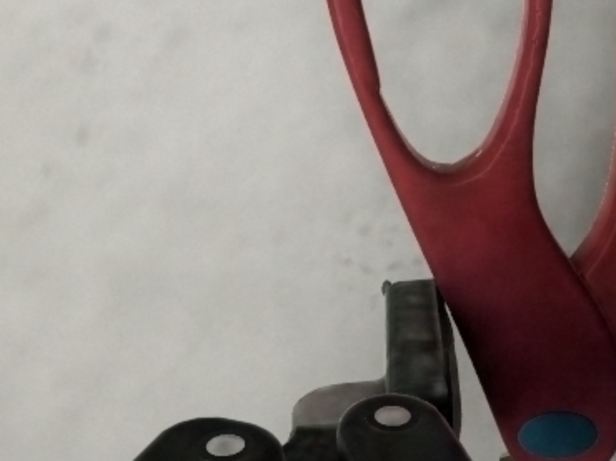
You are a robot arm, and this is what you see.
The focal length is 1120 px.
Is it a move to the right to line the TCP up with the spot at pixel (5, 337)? No.
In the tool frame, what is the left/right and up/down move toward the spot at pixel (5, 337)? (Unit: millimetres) 103 millimetres left / 24 millimetres down.
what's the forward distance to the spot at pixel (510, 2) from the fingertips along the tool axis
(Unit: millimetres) 56 millimetres.
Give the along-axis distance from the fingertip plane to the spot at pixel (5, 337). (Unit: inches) 2.2 inches.
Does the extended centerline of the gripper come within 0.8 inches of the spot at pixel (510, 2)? No.
